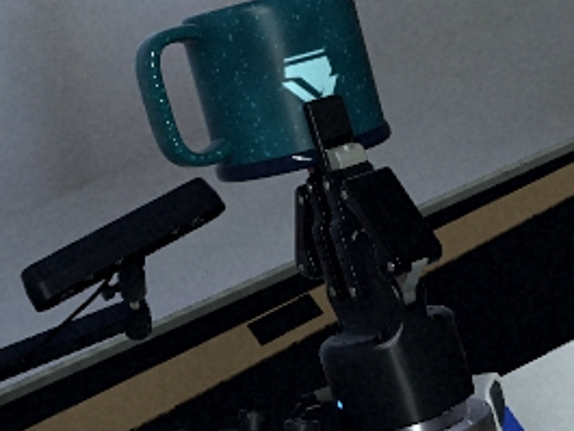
* **closest between the spot at pixel 161,330 and the dark teal mug at 321,46:** the dark teal mug at 321,46
* **the spot at pixel 180,354 depth (from camera):** 225cm
* **the spot at pixel 369,295 or the spot at pixel 265,351 in front:** the spot at pixel 369,295
* **distance from the dark teal mug at 321,46 to the spot at pixel 471,302:** 163cm
* **viewer distance to the spot at pixel 471,302:** 233cm
* **depth reading for the spot at pixel 505,172:** 246cm
* **the spot at pixel 486,302 distance to camera:** 233cm
